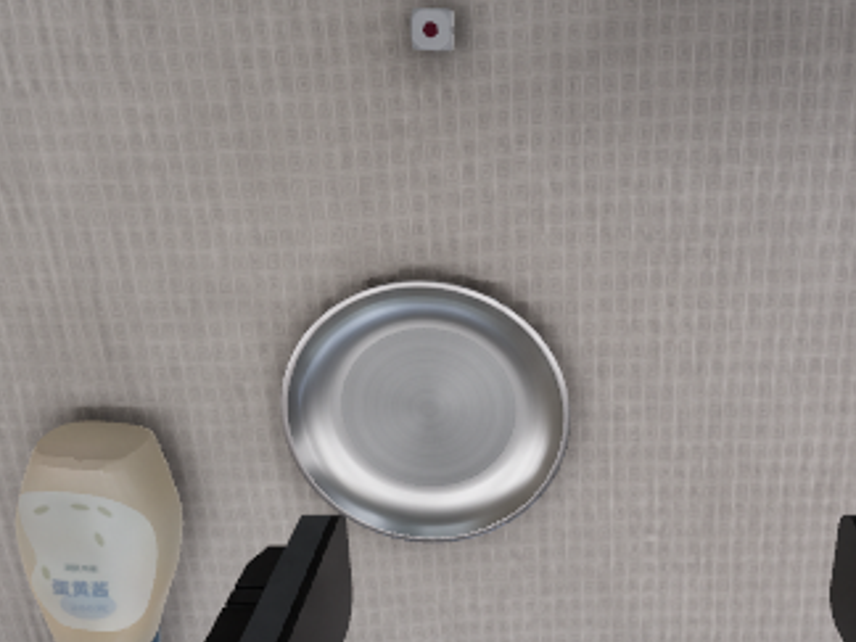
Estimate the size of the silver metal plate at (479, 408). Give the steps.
Actual span ≈ 14.0 cm
Edge pixels: (280, 412), (570, 412)
Span in pixels = 570 − 280 = 290 px
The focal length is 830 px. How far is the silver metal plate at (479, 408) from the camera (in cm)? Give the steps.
Distance = focal length × actual span ÷ span in pixels = 830 × 14.0 ÷ 290 = 40.1 cm
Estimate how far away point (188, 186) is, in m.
0.38
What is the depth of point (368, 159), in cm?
37.1
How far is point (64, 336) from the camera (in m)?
0.40
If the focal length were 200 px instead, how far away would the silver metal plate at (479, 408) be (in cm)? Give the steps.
Distance = focal length × actual span ÷ span in pixels = 200 × 14.0 ÷ 290 = 9.7 cm
